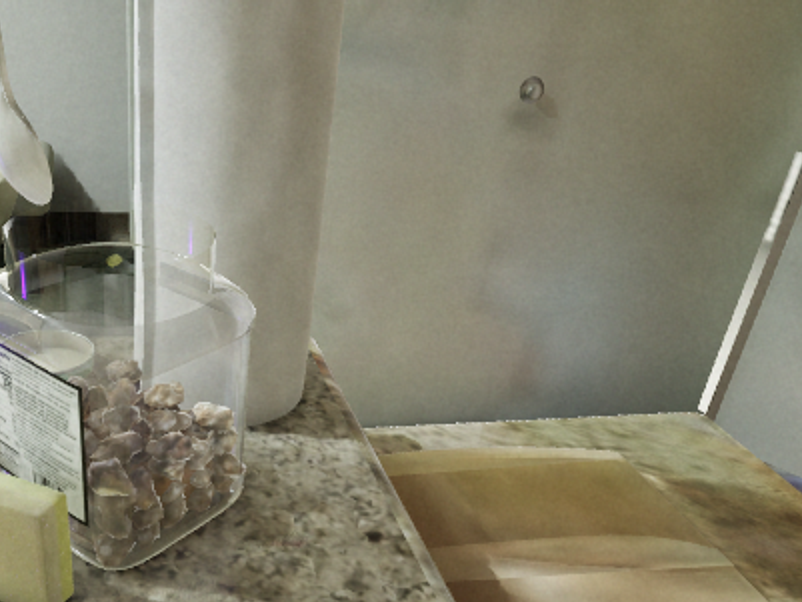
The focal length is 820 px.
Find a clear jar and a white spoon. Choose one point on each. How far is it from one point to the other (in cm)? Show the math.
Clear jar: at (115, 285), depth ≈ 38.2 cm
White spoon: at (13, 157), depth ≈ 37.9 cm
Difference across the image ≈ 7.5 cm
Depth difference = 38.2 − 37.9 = 0.3 cm
Total distance = √(difference across the image² + depth difference²) = √(7.5² + 0.3²) = 7.5 cm
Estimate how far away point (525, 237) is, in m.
2.064
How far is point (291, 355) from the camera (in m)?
0.582
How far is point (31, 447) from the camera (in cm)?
43.7
